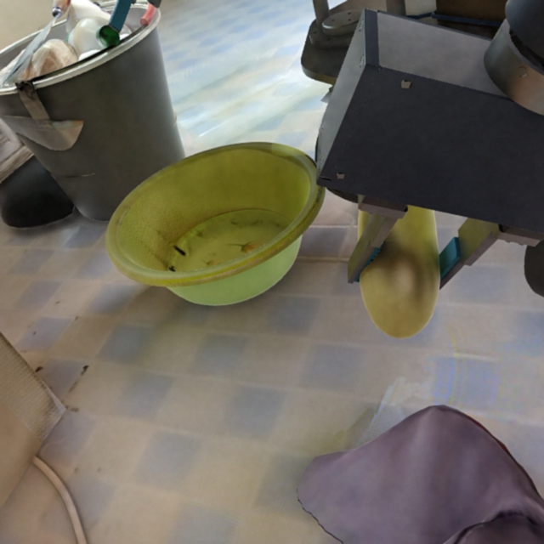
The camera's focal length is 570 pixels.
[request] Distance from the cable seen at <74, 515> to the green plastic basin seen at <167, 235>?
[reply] 0.426 meters
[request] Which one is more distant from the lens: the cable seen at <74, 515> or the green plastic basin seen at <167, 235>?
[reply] the green plastic basin
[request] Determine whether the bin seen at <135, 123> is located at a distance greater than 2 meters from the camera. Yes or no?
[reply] no
